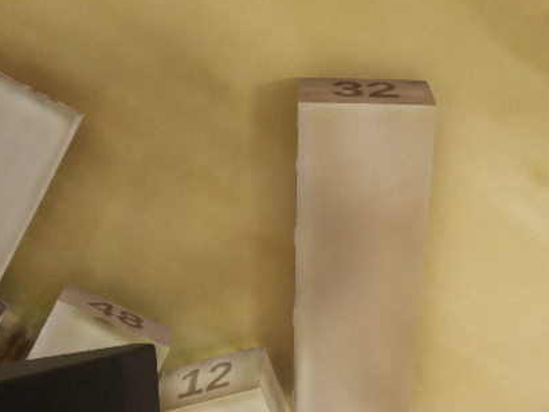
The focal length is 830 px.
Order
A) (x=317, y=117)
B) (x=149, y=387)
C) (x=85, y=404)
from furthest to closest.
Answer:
(x=317, y=117)
(x=149, y=387)
(x=85, y=404)

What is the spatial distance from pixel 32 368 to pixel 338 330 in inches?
3.41

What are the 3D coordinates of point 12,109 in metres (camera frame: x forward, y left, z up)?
(0.129, 0.040, 0.015)

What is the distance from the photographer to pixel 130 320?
0.153m

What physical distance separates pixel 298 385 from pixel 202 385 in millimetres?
19

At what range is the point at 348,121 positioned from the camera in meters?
0.128

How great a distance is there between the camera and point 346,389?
150mm

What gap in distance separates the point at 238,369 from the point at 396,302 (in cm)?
3.5

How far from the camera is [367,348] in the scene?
0.146m

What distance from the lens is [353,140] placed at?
130 mm

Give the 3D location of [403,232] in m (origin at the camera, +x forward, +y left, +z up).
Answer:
(0.136, -0.021, -0.004)

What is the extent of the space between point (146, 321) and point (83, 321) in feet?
0.048

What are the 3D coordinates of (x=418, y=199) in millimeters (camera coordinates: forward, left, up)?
(133, -23, 1)

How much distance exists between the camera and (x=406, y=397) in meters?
0.151

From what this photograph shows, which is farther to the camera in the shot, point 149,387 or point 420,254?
point 420,254

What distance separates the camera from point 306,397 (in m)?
0.151

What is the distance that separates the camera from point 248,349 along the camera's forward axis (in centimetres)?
16.3

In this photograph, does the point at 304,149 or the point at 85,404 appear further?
the point at 304,149

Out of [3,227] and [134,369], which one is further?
[3,227]

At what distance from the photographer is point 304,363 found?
0.486 feet

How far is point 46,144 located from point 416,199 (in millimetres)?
59

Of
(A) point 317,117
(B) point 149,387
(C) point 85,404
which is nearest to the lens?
(C) point 85,404

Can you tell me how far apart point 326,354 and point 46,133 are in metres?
0.061
